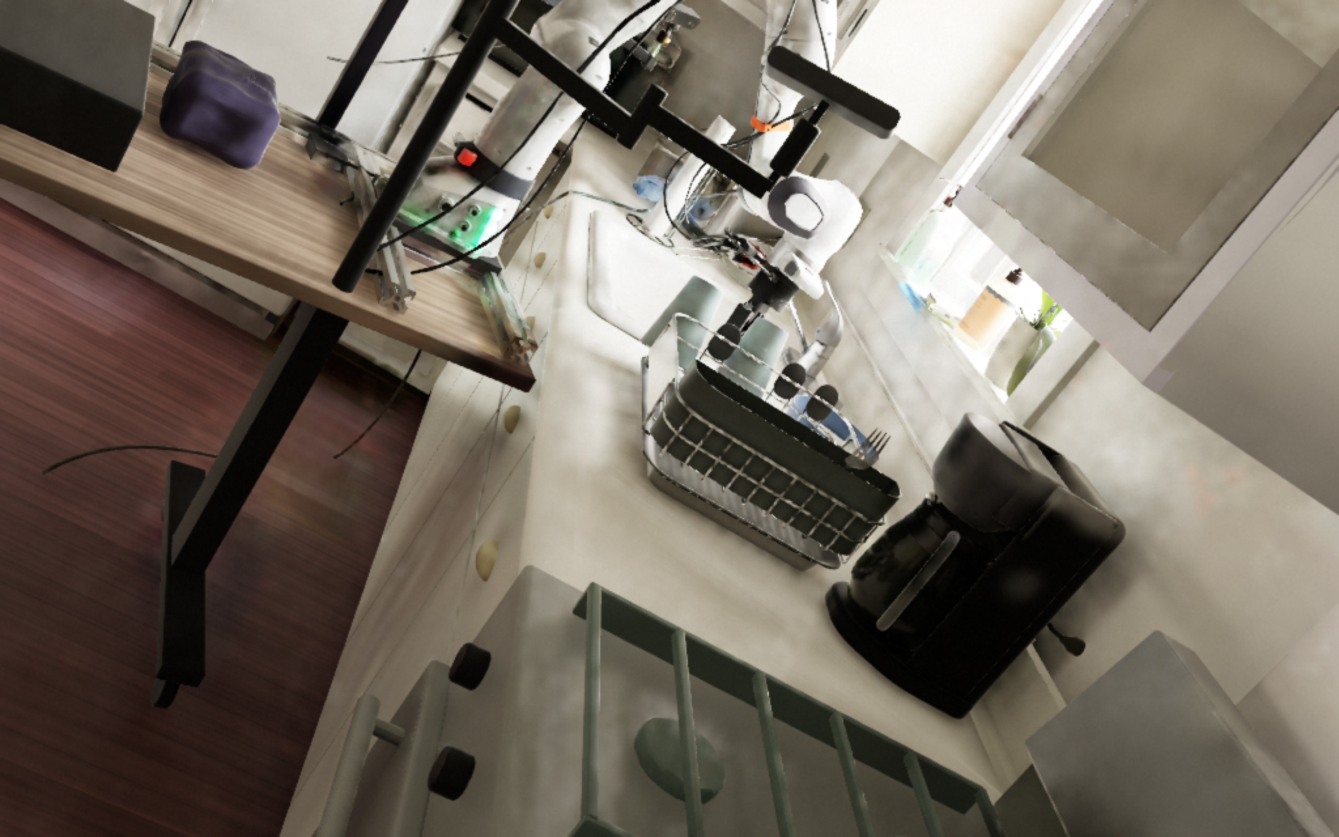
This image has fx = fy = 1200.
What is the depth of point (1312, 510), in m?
1.223
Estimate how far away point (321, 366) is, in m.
1.976
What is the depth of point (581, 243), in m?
2.232
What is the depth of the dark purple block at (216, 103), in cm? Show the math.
Physical span ~ 16.0 cm
Edge pixels: (168, 81), (275, 131)
Span in the image = sqrt((275 - 168)**2 + (131 - 81)**2) = 118 px
Depth = focal length * physical span / span in the image = 1200 * 16.0 / 118 = 162.7 cm
